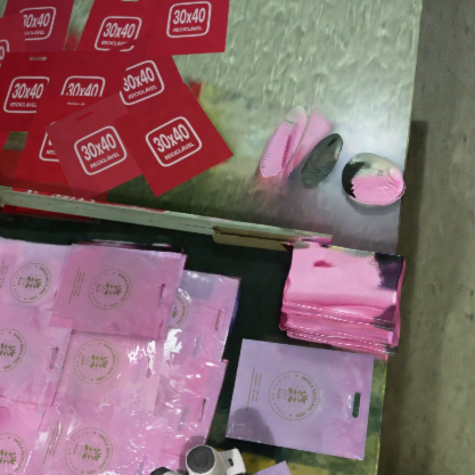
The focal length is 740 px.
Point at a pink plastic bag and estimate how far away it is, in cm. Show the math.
Location: (116, 294)
Endpoints: (60, 284), (171, 296)
Apparent size = √((171 - 60)² + (296 - 284)²) = 112 px
Actual size ≈ 40.7 cm
Distance = focal length · actual size / apparent size = 740 · 40.7 / 112 = 268.9 cm
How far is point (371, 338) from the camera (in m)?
2.243
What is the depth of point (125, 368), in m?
2.436
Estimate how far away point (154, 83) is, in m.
2.937
